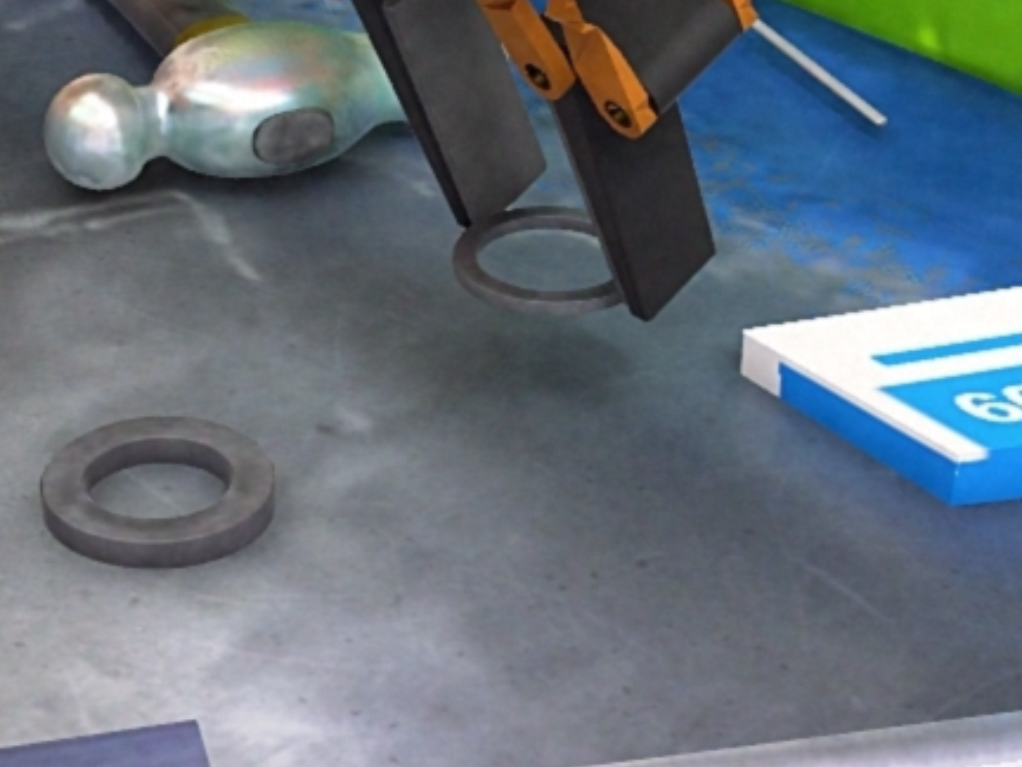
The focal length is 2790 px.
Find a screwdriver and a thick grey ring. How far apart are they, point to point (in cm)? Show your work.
Screwdriver: at (767, 34), depth ≈ 70.5 cm
Thick grey ring: at (173, 536), depth ≈ 51.1 cm
Difference across the image ≈ 16.6 cm
Depth difference = 70.5 - 51.1 = 19.4 cm
Distance = sqrt(difference across the image^2 + depth difference^2) = sqrt(16.6^2 + 19.4^2) = 25.5 cm
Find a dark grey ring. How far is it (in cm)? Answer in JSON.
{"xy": [500, 297], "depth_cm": 53.4}
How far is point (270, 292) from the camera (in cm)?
60.2
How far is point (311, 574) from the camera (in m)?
0.51
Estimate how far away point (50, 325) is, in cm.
58.8
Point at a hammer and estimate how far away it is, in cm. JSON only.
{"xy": [228, 110], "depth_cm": 62.8}
